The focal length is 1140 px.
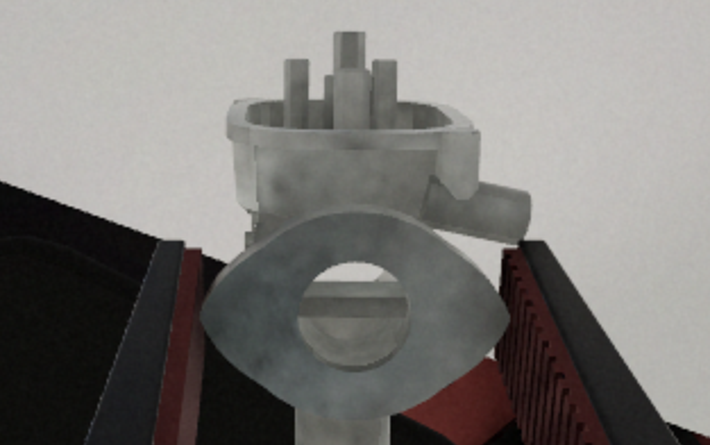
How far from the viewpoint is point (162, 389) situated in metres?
0.154

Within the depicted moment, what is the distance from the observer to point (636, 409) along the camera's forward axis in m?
0.153

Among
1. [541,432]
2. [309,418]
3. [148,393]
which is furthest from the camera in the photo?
[309,418]

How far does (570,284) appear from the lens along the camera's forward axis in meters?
0.184

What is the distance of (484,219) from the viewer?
0.197 meters

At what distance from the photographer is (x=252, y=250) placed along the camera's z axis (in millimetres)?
189

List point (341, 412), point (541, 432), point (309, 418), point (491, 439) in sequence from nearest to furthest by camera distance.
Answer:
point (541, 432) → point (341, 412) → point (309, 418) → point (491, 439)

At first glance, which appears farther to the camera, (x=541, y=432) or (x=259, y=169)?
(x=259, y=169)

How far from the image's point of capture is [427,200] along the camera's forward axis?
195mm

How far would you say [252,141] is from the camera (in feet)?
0.639

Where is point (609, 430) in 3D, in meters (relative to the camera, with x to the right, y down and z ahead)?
(0.032, 0.026, 0.149)

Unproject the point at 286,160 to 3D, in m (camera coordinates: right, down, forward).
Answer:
(-0.012, -0.011, 0.194)

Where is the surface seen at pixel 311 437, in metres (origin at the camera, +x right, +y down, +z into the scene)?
(-0.008, 0.040, 0.215)

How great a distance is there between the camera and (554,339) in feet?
0.560

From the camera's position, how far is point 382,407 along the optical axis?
0.194 metres

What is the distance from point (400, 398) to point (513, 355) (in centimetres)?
2.0

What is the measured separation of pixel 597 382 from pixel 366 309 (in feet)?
0.162

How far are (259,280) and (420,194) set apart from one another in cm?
3.2

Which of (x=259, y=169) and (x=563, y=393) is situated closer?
(x=563, y=393)

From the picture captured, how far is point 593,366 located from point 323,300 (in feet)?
0.169

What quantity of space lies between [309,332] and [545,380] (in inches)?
1.94

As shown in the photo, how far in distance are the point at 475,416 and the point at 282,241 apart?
0.932 meters

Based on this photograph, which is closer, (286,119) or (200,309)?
(200,309)
